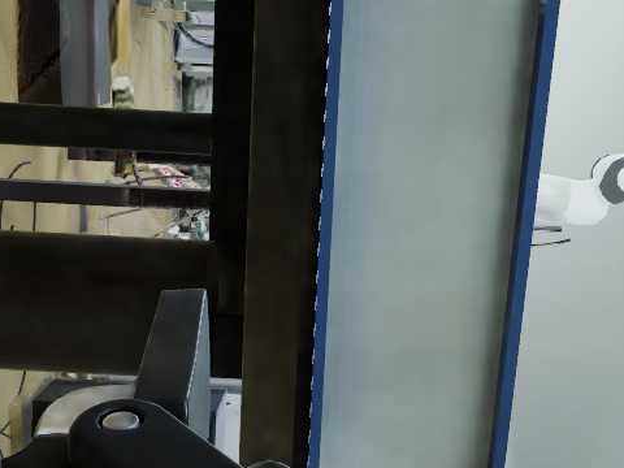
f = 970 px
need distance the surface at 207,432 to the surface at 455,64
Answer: The 3D distance between the surface at 207,432 and the surface at 455,64 comes to 8.7 cm.
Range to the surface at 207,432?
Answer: From the viewpoint of this photo, the surface at 207,432 is 15.1 cm away.
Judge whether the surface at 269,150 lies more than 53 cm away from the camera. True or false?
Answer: False
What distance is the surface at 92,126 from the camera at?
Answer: Along the camera's viewing axis, the surface at 92,126 is 88.3 cm out.
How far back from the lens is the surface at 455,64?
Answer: The range from the camera to the surface at 455,64 is 19.0 cm.
